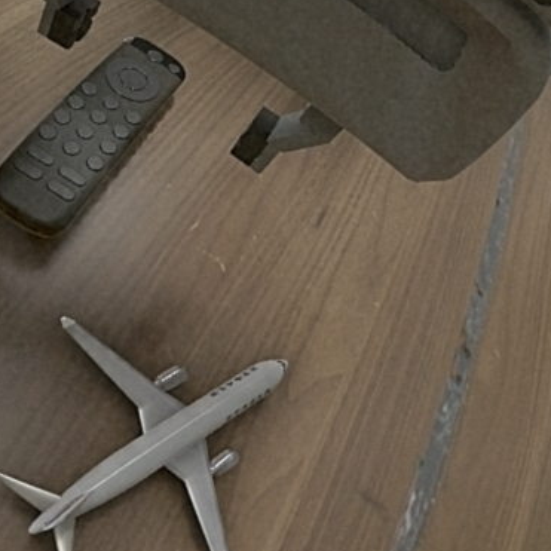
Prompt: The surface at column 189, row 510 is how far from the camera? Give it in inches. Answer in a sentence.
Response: The distance between the camera and the surface at column 189, row 510 comes out to 9.4 inches.

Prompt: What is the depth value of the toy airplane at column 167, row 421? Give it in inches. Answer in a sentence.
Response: From the viewpoint of this photo, the toy airplane at column 167, row 421 is 9.1 inches away.

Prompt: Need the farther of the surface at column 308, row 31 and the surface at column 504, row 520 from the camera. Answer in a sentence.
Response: Comparing the surface at column 308, row 31 with the surface at column 504, row 520, the object at greater depth is the surface at column 504, row 520.

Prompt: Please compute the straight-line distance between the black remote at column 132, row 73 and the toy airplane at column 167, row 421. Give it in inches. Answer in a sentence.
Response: The distance from the black remote at column 132, row 73 to the toy airplane at column 167, row 421 is 7.2 inches.

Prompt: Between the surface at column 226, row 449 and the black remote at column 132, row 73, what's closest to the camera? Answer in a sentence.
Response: Between the surface at column 226, row 449 and the black remote at column 132, row 73, the one that comes first in depth is the surface at column 226, row 449.

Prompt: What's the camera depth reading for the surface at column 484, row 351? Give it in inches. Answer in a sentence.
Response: The surface at column 484, row 351 is at a depth of 15.6 inches.

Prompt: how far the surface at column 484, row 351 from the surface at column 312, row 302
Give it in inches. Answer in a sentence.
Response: A string stretched from the surface at column 484, row 351 to the surface at column 312, row 302 would measure 5.9 inches.

